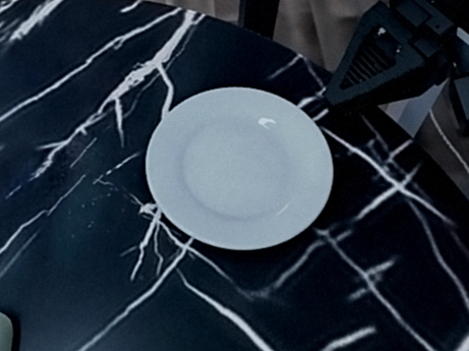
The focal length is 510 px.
**Give me the depth of the white plate. (in meters) Just the number.**
0.417

**How broad is the white plate? (in meters) Just the number.**
0.154

